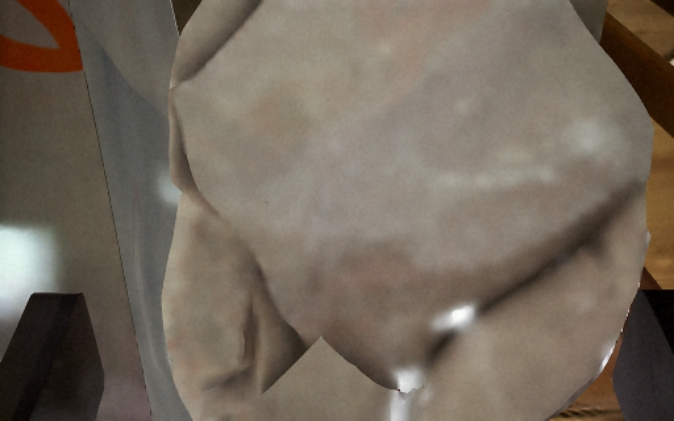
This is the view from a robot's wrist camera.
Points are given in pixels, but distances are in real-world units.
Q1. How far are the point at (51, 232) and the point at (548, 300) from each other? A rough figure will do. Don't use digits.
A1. nine centimetres

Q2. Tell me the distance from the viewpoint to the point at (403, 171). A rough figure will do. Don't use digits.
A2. ten centimetres

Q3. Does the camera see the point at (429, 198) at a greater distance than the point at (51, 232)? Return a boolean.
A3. false

